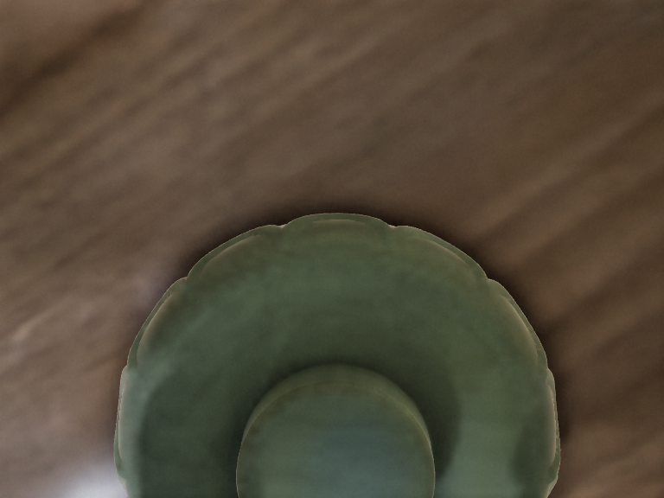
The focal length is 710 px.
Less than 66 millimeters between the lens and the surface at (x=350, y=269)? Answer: No
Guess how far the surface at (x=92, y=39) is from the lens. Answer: Approx. 112 millimeters
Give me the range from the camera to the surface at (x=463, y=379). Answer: Approx. 98 millimeters
